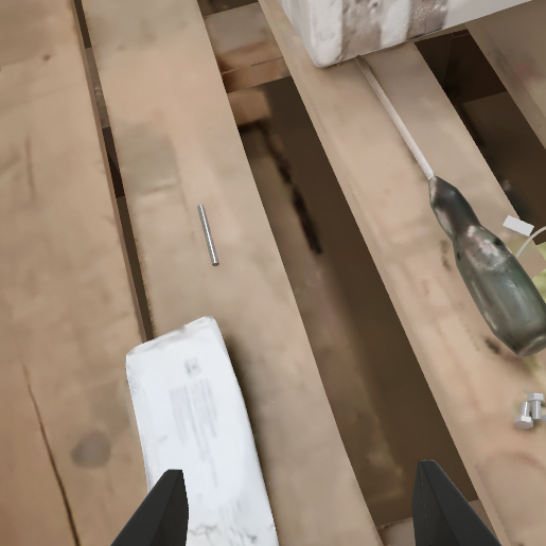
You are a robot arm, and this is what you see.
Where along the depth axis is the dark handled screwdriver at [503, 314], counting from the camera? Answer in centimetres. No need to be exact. 32
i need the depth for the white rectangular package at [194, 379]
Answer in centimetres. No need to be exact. 32
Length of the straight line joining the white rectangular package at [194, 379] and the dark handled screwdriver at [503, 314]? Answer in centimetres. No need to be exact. 17
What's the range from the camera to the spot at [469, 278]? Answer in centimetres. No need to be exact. 34
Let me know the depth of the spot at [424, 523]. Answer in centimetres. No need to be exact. 11
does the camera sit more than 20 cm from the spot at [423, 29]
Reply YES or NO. YES
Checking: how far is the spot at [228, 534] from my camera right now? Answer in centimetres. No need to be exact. 28
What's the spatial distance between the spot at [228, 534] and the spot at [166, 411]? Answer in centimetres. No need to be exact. 7
